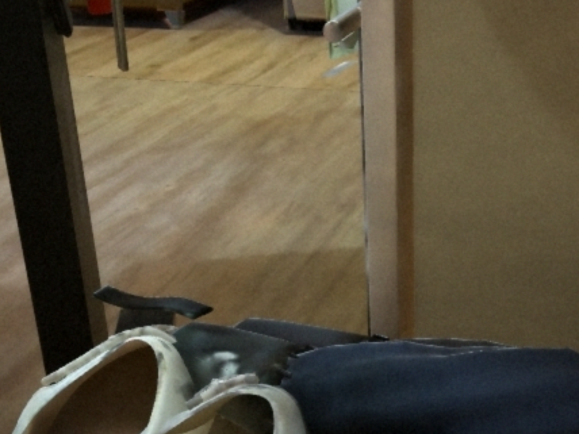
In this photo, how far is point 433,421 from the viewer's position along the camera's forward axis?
381mm

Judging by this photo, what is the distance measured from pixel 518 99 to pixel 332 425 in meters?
0.186

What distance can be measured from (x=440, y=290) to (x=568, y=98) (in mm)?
132

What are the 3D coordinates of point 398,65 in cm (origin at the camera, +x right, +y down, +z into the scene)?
(5.6, -7.8, 46.7)

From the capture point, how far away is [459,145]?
0.471 metres

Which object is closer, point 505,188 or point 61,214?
point 505,188

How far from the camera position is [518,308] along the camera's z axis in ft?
1.624

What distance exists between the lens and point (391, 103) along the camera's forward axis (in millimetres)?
471

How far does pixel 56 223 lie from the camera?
2.375 feet

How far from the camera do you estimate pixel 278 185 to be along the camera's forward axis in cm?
201.0

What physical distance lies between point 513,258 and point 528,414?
0.130 m

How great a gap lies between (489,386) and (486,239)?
0.417ft

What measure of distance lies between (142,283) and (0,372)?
12.68 inches

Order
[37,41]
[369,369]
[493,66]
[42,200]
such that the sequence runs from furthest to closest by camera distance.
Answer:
1. [42,200]
2. [37,41]
3. [493,66]
4. [369,369]

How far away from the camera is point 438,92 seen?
46.3 cm

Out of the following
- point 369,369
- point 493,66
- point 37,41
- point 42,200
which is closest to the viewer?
point 369,369

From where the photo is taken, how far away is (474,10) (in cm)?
44.0

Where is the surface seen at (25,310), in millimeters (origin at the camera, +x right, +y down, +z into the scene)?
(-455, 160, 1553)

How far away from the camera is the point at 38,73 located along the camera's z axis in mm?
674

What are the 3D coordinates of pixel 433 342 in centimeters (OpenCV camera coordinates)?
(7.3, 6.4, 45.9)

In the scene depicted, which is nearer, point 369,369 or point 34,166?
point 369,369

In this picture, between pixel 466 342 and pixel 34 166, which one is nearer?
pixel 466 342

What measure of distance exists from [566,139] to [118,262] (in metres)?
1.340
